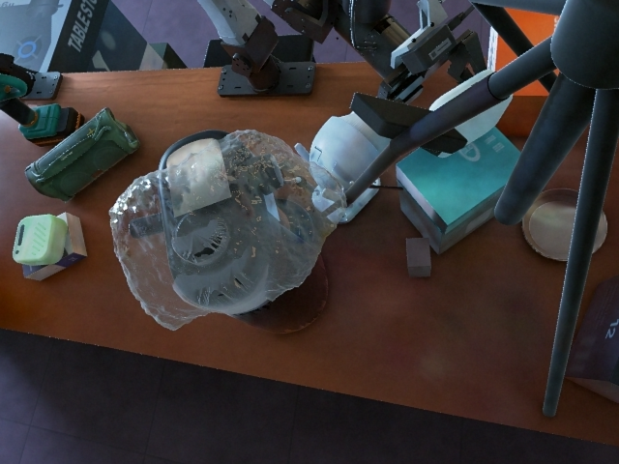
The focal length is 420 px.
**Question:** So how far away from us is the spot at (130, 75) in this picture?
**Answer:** From the viewpoint of this photo, the spot at (130, 75) is 37.4 in away.

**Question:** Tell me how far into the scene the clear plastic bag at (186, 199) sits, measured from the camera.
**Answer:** Along the camera's viewing axis, the clear plastic bag at (186, 199) is 17.4 in out.

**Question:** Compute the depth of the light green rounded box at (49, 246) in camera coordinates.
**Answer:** Along the camera's viewing axis, the light green rounded box at (49, 246) is 30.5 in out.

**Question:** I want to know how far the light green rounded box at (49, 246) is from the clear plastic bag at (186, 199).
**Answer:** In the real scene, the light green rounded box at (49, 246) and the clear plastic bag at (186, 199) are separated by 19.1 in, point to point.

